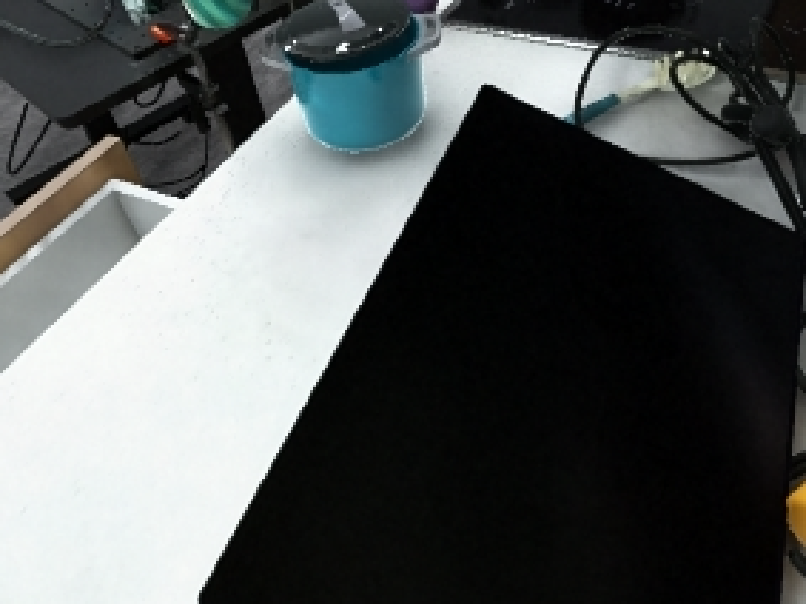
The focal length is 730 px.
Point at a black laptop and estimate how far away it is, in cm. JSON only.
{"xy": [556, 494], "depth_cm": 33.3}
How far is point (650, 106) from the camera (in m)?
0.620
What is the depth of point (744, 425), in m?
0.381
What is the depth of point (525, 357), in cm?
36.8
